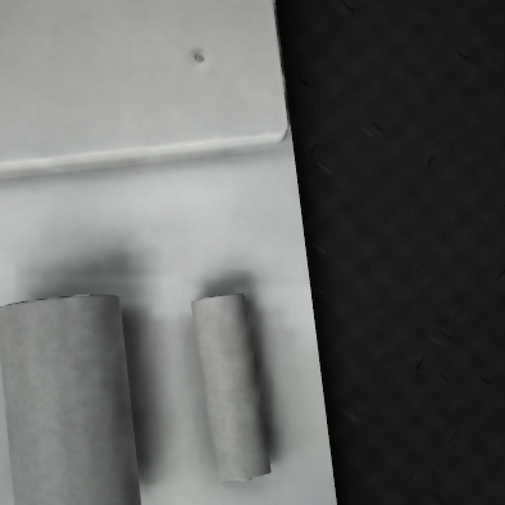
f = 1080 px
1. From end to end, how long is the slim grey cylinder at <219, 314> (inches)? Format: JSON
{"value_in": 2.0}
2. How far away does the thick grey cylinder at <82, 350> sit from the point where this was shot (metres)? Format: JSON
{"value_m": 0.275}
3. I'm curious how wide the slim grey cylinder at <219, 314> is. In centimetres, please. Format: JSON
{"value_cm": 1.5}
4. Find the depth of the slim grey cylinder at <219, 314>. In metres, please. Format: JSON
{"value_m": 0.293}
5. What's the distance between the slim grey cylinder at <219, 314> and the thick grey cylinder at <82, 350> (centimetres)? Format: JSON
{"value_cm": 4.1}
